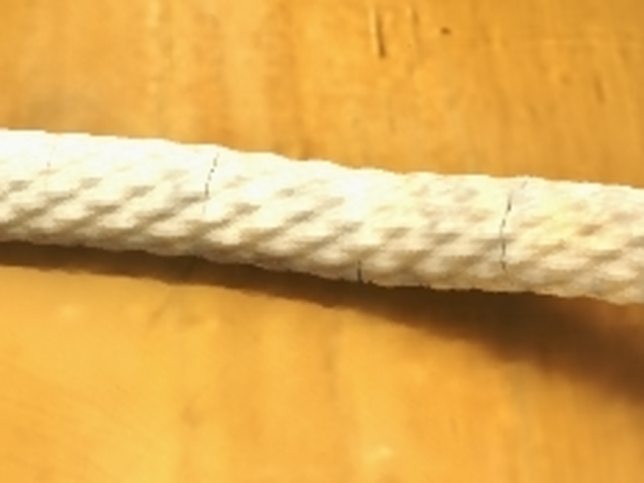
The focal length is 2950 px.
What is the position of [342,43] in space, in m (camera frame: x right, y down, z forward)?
(0.003, -0.033, 0.494)

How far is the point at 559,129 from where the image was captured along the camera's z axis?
0.478 meters

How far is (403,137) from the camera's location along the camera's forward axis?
0.478m

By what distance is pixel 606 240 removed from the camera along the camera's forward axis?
16.68 inches

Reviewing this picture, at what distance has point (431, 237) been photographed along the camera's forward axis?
437 millimetres

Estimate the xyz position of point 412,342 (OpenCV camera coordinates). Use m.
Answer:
(0.014, 0.015, 0.445)

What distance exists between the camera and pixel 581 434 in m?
0.432

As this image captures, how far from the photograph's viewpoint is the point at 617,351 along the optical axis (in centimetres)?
44.3

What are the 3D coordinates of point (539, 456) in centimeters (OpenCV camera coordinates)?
(3.2, 3.1, 42.9)

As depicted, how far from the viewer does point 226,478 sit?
427 millimetres

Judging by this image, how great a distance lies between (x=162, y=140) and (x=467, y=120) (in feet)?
0.175

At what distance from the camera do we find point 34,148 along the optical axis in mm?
454

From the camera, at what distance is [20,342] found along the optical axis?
0.447m
